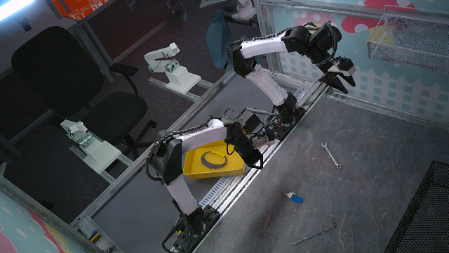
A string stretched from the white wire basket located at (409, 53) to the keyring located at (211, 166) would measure 33.5 inches.
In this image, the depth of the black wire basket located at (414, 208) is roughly 27.6 inches.
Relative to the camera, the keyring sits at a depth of 55.4 inches.
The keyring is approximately 4.6 inches in width.
